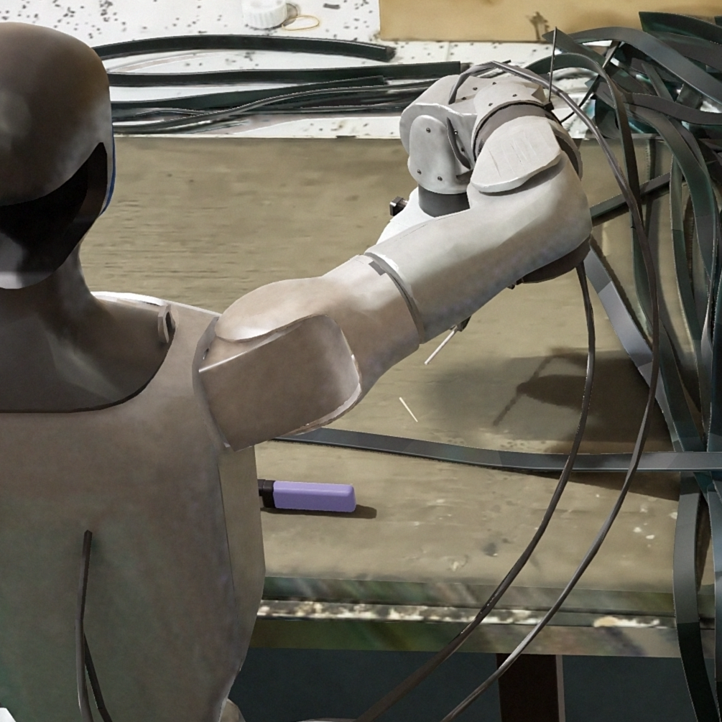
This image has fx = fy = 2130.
The black straps at pixel column 361, row 78 has a depth from the camera of 6.4 feet.
The distance from the long black strap at pixel column 698, row 674 to the black straps at pixel column 361, row 78 is 2.3 feet.
Seen from the camera, the purple lighter at pixel column 344, row 496 lies at a depth of 5.1 feet.
The spot at pixel column 185, row 472 lies at roughly 4.0 feet from the camera.
The depth of the spot at pixel column 226, row 461 is 4.1 feet.
From where the picture was taken, the long black strap at pixel column 698, row 674 is about 4.8 feet away.
Out of the spot at pixel column 458, row 528 and the spot at pixel column 143, row 89, the one further from the camera is the spot at pixel column 143, row 89.
Measured from the camera, the spot at pixel column 143, row 163 is 6.1 feet away.
